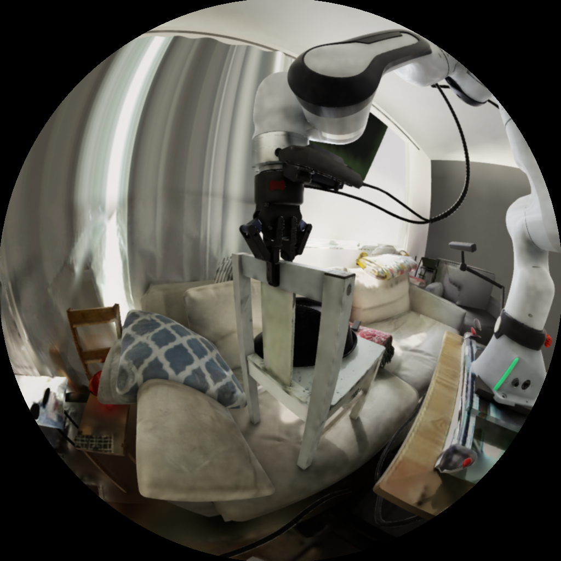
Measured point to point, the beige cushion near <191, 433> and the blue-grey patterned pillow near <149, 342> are 0.290 meters apart.
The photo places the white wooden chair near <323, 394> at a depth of 0.259 meters.
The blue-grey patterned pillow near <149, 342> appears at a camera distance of 0.448 meters.
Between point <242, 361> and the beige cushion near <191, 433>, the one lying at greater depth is point <242, 361>.
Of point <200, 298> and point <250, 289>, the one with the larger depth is point <200, 298>.
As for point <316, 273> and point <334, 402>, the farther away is point <334, 402>.
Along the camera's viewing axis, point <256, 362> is 0.418 meters out.
